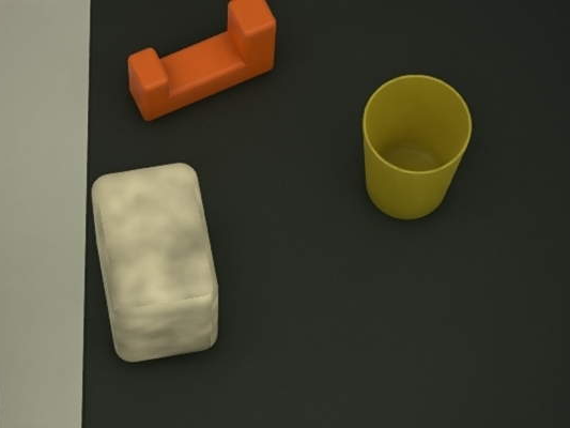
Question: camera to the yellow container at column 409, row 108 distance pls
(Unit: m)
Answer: 1.74 meters

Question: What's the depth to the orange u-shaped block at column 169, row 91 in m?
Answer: 1.77 meters

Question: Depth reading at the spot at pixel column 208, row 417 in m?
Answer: 1.72 meters

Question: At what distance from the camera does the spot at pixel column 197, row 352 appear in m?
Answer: 1.73 meters

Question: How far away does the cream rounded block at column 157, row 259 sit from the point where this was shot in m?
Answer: 1.64 meters

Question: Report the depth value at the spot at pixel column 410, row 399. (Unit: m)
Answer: 1.72 meters

